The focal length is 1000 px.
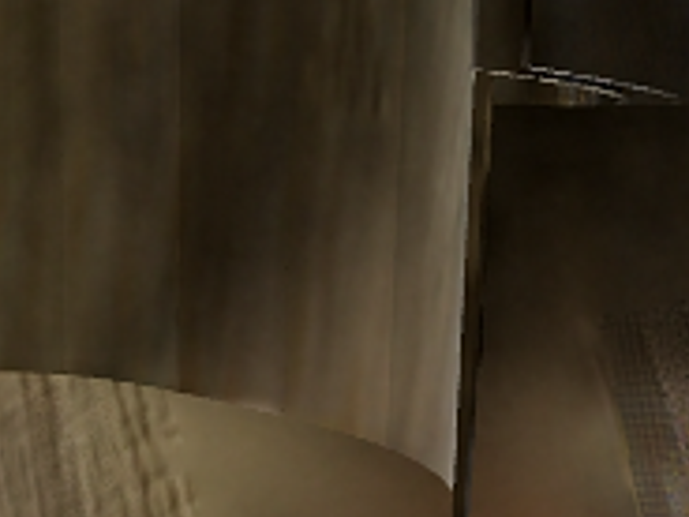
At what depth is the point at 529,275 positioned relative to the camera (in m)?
0.24

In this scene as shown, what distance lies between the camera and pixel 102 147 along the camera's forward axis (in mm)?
308

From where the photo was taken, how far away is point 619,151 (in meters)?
0.22

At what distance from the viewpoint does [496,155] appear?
245mm

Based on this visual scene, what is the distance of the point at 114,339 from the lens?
0.31m

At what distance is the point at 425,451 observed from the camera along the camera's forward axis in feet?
0.77

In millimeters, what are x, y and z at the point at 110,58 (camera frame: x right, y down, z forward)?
(-62, -55, 305)

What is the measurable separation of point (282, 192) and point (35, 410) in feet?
0.54

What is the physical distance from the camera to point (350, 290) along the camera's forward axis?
25.7 cm

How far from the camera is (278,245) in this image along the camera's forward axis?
0.900ft

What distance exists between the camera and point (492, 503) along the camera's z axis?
0.816 feet

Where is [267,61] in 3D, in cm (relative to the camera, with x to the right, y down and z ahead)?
(-1.8, -5.0, 27.3)

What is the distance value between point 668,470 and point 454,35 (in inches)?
4.21

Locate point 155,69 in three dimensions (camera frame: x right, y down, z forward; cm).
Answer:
(-4.9, -5.1, 29.7)
